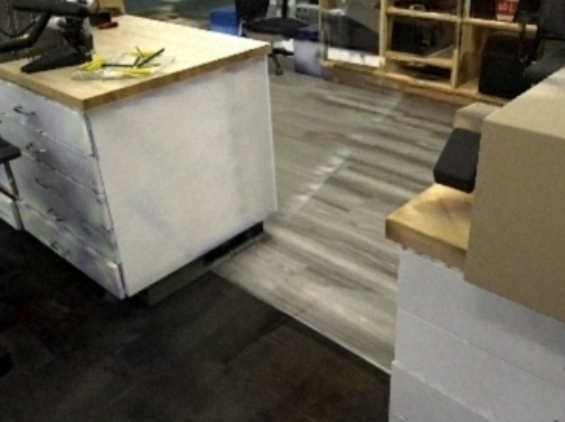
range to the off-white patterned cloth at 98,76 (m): 1.86
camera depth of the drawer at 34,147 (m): 2.13
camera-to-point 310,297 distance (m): 2.23
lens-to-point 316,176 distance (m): 3.11
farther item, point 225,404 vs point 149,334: point 149,334
